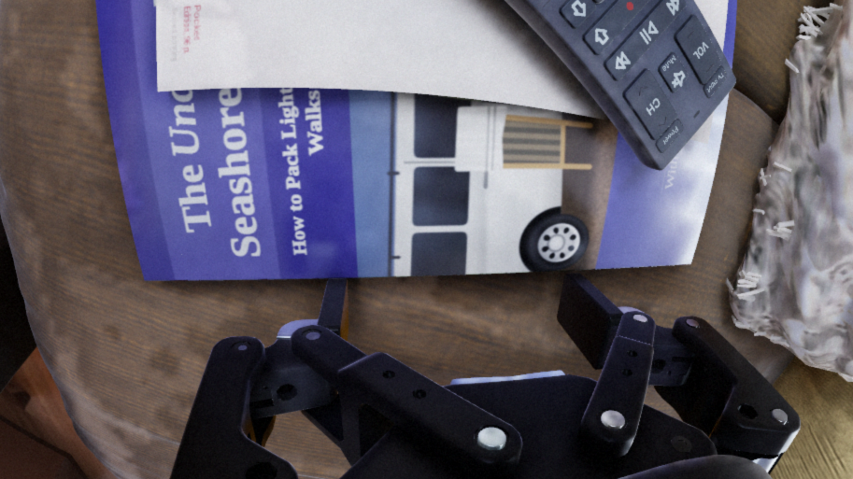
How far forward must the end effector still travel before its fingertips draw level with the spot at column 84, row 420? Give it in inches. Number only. 1.2
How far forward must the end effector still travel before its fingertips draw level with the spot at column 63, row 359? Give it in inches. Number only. 0.5
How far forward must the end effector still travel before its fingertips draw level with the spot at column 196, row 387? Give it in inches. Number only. 0.3
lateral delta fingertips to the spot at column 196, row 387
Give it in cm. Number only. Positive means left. +12.4
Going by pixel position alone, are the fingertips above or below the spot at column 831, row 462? Above.
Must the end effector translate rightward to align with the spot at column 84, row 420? No.
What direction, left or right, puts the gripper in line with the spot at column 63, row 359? left
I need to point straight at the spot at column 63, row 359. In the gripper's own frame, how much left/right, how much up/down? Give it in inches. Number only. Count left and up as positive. (+8.6, -2.3)
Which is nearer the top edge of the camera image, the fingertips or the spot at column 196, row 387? The fingertips.
